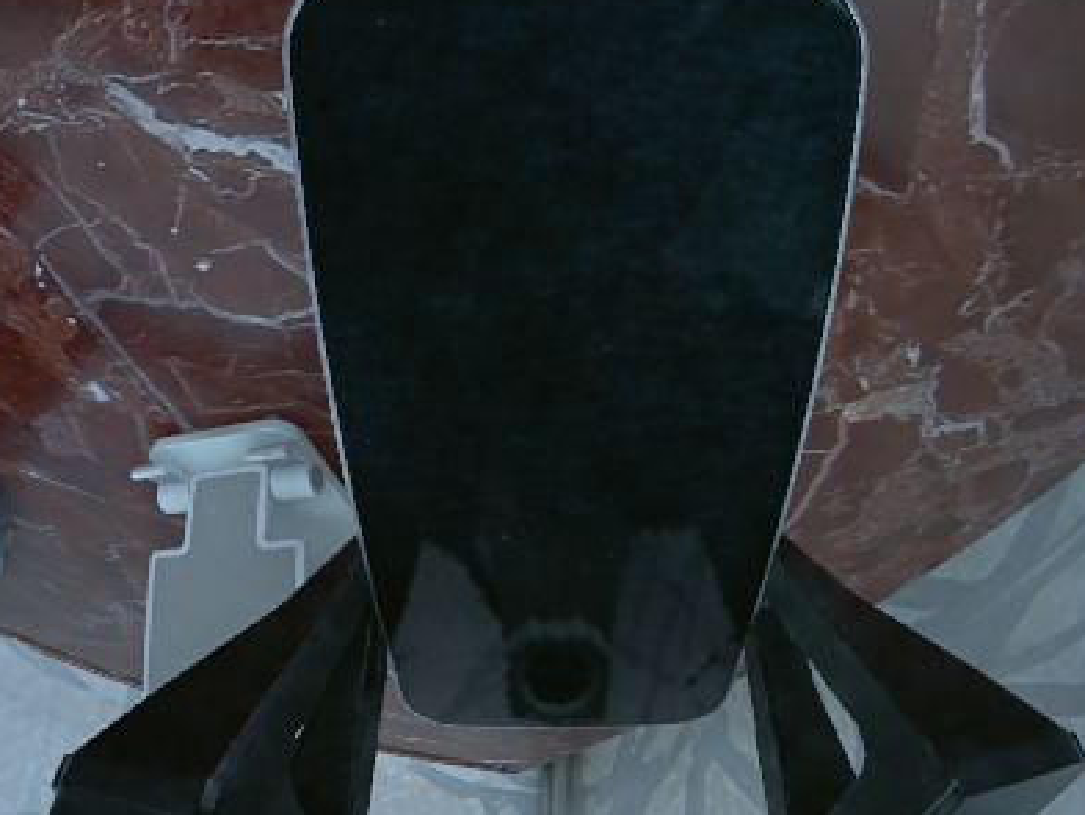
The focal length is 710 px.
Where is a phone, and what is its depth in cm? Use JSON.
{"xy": [559, 192], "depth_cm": 8.3}
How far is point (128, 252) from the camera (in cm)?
17.1
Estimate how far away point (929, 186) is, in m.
0.162
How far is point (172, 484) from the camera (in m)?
0.226
